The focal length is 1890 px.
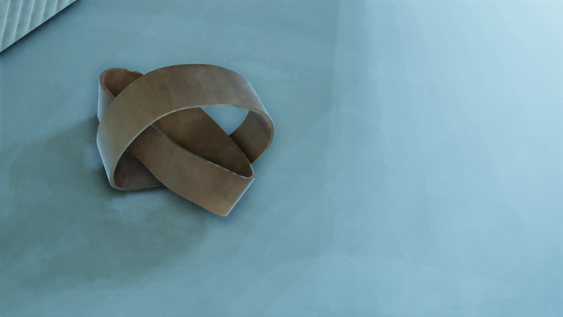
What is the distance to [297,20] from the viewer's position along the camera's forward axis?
21.99 inches

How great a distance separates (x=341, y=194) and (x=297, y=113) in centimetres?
3.3

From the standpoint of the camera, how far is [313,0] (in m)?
0.568

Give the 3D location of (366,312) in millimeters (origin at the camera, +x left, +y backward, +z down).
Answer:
(-21, -472, 38)

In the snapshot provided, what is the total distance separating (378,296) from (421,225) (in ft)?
0.104

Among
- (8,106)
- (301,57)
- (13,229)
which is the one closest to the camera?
(13,229)

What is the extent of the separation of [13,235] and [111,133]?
35mm

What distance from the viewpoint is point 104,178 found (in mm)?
490

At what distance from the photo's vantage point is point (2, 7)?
0.500m

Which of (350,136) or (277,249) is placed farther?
(350,136)

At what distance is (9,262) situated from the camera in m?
0.461

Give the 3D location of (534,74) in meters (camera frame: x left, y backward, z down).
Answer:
(-0.075, -0.562, -0.025)

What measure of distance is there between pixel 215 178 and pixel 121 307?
0.043 m

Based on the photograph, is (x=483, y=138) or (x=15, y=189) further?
(x=483, y=138)

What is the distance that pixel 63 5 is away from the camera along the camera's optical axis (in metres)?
0.533

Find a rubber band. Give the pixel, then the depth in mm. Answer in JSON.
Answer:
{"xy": [207, 83], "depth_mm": 472}

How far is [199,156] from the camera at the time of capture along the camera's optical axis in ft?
1.625

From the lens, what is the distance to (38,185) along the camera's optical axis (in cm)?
48.3
